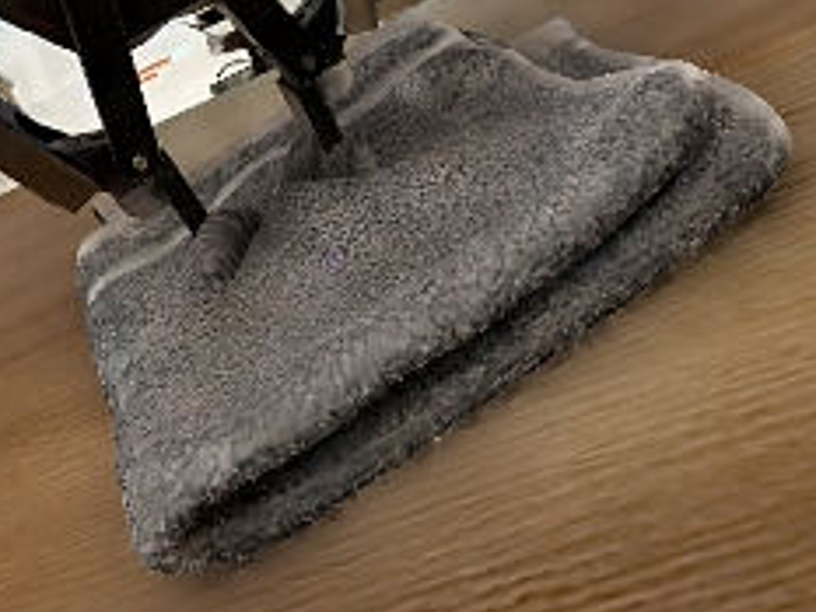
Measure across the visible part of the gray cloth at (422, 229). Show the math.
Real size ≈ 16.5 cm
Opposite edges: (112, 417), (692, 66)
Size in the image = √((692 − 112)² + (417 − 66)²) = 678 px
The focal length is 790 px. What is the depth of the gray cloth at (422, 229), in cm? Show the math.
Depth = focal length × real size / size in the image = 790 × 16.5 / 678 = 19.2 cm
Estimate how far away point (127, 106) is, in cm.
21.2
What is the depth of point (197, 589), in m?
0.174
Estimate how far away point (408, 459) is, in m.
0.178
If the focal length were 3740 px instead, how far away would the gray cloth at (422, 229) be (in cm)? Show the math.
Depth = focal length × real size / size in the image = 3740 × 16.5 / 678 = 91.0 cm
